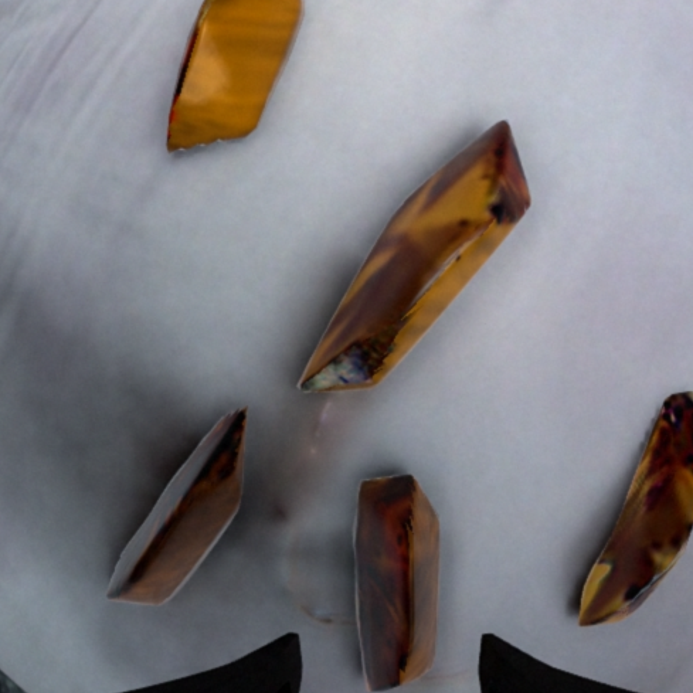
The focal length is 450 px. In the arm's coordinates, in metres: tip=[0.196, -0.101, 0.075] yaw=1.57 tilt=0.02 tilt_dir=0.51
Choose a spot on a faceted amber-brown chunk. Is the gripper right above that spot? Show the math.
Faceted amber-brown chunk: pixel (250, 31)
Going straight down, the gripper lands at: (390, 642)
Offset right in the picture ≈ -0.044 m
Offset up in the picture ≈ 0.180 m
Picture right, in the arm's axes = (cos(yaw), sin(yaw)) = (cos(1.57), sin(1.57)) = (0.001, 1.000)
Picture up, in the arm's axes = (-sin(yaw), cos(yaw)) = (-1.000, 0.001)
Move = offset right × picture right + offset up × picture up = -0.044 × (0.001, 1.000) + 0.180 × (-1.000, 0.001) = (-0.180, -0.044) m
Goal = tip + move = (0.196, -0.101) + (-0.180, -0.044) = (0.016, -0.145) m
Length of the move = √((-0.180)² + (-0.044)²) = 0.185 m
Lined up (within 0.02 m)? 0.185 ≥ 0.02, so no
